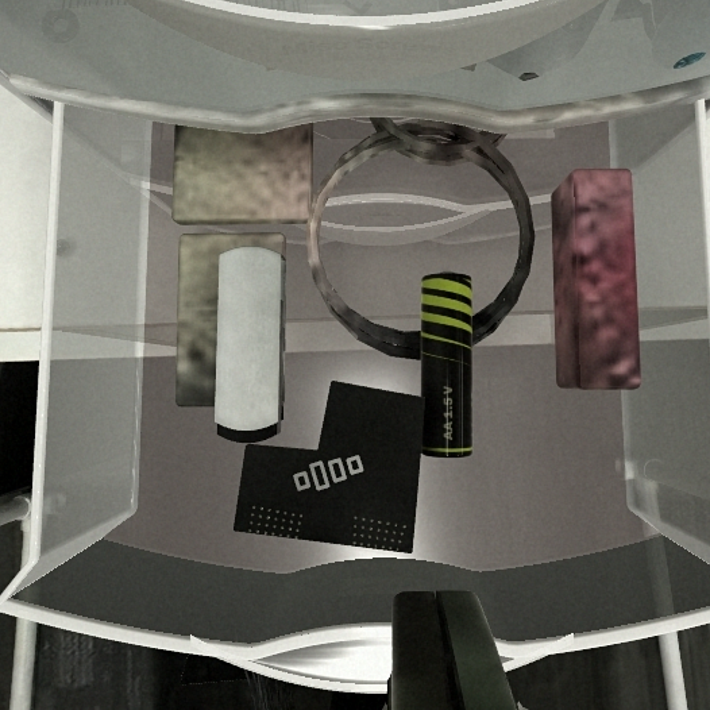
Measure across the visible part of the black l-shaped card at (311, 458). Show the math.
Physical size: about 4.6 cm
Edge pixels: (244, 450), (419, 473)
Size in pixels = sqrt((419 - 244)^2 + (473 - 450)^2) = 177 px
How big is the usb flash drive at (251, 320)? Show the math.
Physical size: about 5.4 cm
Edge pixels: (248, 442), (253, 245)
Size in pixels = sqrt((253 - 248)^2 + (442 - 245)^2) = 197 px
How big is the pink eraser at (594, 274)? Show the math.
Physical size: about 5.9 cm
Edge pixels: (592, 168), (598, 389)
Size in pixels = sqrt((598 - 592)^2 + (389 - 168)^2) = 221 px
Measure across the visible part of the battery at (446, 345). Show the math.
Physical size: about 4.9 cm
Edge pixels: (446, 271), (446, 457)
Size in pixels = 457 - 271 = 186 px
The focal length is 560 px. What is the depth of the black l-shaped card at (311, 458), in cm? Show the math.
Distance = focal length * physical size / size in pixels = 560 * 4.6 / 177 = 14.6 cm
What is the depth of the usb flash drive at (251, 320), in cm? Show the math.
Distance = focal length * physical size / size in pixels = 560 * 5.4 / 197 = 15.4 cm
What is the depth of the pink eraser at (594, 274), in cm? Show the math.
Distance = focal length * physical size / size in pixels = 560 * 5.9 / 221 = 15.0 cm
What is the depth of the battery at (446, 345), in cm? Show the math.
Distance = focal length * physical size / size in pixels = 560 * 4.9 / 186 = 14.8 cm
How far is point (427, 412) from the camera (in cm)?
15.0
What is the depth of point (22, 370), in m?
0.898
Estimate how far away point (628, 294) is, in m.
0.149
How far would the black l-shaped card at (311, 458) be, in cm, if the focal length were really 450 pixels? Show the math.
Distance = focal length * physical size / size in pixels = 450 * 4.6 / 177 = 11.7 cm
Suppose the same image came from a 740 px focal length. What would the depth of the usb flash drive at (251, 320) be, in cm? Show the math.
Distance = focal length * physical size / size in pixels = 740 * 5.4 / 197 = 20.3 cm
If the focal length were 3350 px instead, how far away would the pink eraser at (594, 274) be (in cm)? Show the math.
Distance = focal length * physical size / size in pixels = 3350 * 5.9 / 221 = 89.4 cm
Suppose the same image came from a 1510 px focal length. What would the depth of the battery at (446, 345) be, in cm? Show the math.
Distance = focal length * physical size / size in pixels = 1510 * 4.9 / 186 = 39.8 cm
